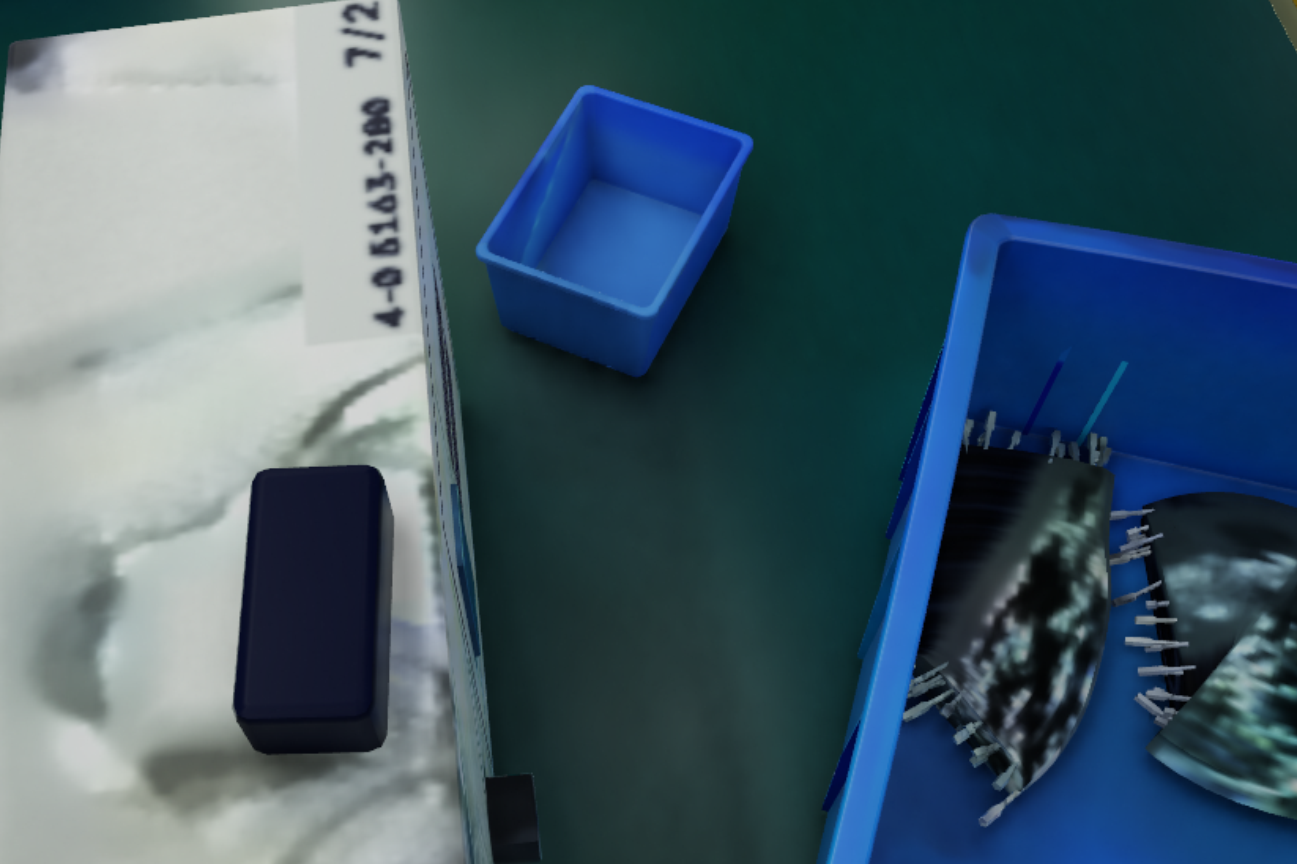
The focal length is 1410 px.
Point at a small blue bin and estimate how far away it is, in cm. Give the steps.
Position in the image: (560, 242)
Edges: (543, 342), (672, 112)
Apparent span = √((672 − 543)² + (342 − 112)²) = 264 px
Actual span ≈ 16.1 cm
Distance from the camera = focal length × actual span / apparent span = 1410 × 16.1 / 264 = 86.0 cm
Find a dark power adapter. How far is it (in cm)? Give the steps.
Position in the image: (334, 694)
Edges: (308, 753), (318, 467)
Apparent span = √((318 − 308)² + (753 − 467)²) = 286 px
Actual span ≈ 9.7 cm
Distance from the camera = focal length × actual span / apparent span = 1410 × 9.7 / 286 = 47.8 cm
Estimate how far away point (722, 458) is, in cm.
85.2
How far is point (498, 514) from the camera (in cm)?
84.7
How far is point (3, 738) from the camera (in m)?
0.474
